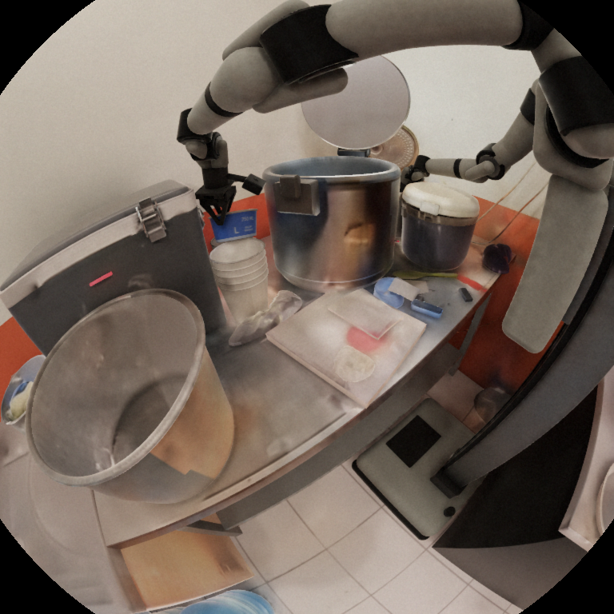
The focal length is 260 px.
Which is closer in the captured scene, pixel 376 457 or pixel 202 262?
pixel 202 262

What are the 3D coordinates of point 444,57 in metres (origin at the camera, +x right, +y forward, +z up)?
(0.560, 0.578, 1.011)

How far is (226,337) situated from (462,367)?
1.34m

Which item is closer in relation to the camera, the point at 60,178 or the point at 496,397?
the point at 60,178

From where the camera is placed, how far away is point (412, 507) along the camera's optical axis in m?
0.69

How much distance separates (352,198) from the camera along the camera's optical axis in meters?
0.52

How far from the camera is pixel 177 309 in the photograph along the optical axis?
39.6 centimetres

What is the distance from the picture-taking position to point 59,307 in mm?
344

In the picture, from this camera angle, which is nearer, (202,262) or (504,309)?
(202,262)

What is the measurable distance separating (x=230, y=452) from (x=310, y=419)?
156 mm

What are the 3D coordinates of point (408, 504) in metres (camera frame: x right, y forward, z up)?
(0.375, 0.696, -0.727)

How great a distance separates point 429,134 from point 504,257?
0.63 metres

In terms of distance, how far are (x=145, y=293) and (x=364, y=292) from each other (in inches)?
19.94

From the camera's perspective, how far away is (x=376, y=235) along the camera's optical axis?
59.8cm

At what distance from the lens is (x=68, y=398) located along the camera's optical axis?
311 millimetres

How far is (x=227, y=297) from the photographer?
58.9cm

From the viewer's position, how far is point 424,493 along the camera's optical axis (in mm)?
716
